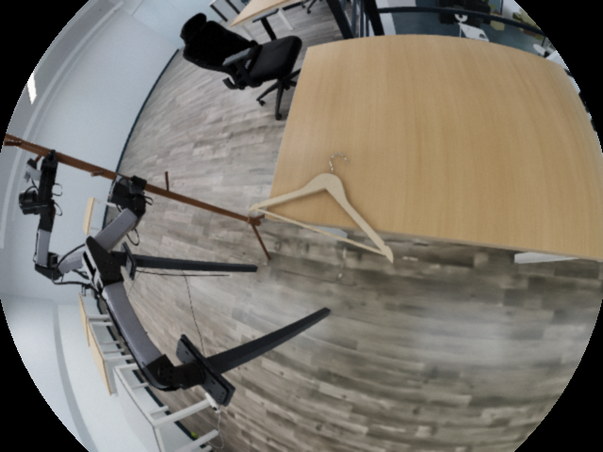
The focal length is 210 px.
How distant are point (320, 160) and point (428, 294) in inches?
37.89

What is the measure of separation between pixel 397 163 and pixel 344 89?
1.085 ft

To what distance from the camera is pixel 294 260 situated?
1.41 meters

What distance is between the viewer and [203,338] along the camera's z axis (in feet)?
5.49

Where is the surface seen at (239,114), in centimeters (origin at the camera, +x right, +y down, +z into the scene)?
(-65.5, -118.4, 199.2)

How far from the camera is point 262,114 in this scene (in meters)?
1.83

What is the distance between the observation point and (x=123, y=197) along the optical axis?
50.8 cm

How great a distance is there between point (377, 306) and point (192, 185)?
2117 mm

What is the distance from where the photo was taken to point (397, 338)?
3.392 feet

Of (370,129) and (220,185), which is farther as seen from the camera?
(220,185)

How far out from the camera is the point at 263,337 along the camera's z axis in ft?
2.21

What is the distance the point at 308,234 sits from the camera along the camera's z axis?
1401 mm

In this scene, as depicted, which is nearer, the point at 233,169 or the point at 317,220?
the point at 317,220

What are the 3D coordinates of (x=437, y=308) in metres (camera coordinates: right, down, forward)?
(0.763, 0.462, 0.968)

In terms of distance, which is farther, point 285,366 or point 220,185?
point 220,185

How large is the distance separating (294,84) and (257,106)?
520 mm

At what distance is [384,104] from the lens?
1.760ft
